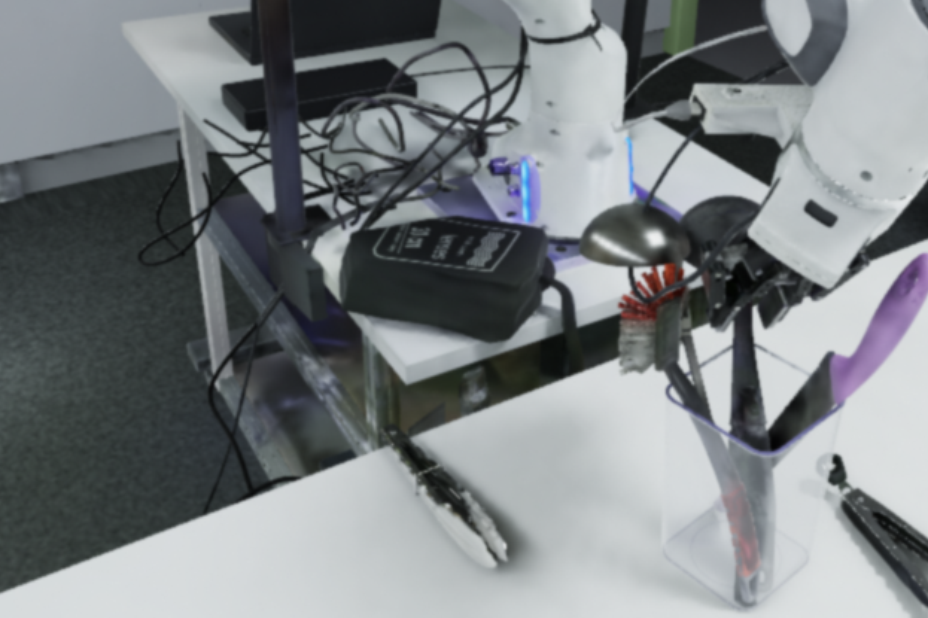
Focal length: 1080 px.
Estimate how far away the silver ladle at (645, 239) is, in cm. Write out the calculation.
Real size ≈ 8.3 cm
Edge pixels: (587, 225), (689, 250)
Apparent size = √((689 - 587)² + (250 - 225)²) = 105 px
Distance = focal length × real size / apparent size = 1080 × 8.3 / 105 = 85.4 cm
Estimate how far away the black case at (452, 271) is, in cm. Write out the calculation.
Real size ≈ 25.2 cm
Edge pixels: (348, 241), (574, 307)
Apparent size = √((574 - 348)² + (307 - 241)²) = 235 px
Distance = focal length × real size / apparent size = 1080 × 25.2 / 235 = 115.8 cm
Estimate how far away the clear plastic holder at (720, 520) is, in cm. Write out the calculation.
Real size ≈ 12.8 cm
Edge pixels: (664, 461), (823, 497)
Apparent size = √((823 - 664)² + (497 - 461)²) = 163 px
Distance = focal length × real size / apparent size = 1080 × 12.8 / 163 = 84.8 cm
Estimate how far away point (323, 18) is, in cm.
179.8
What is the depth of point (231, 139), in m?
1.528
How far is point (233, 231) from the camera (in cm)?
189.9
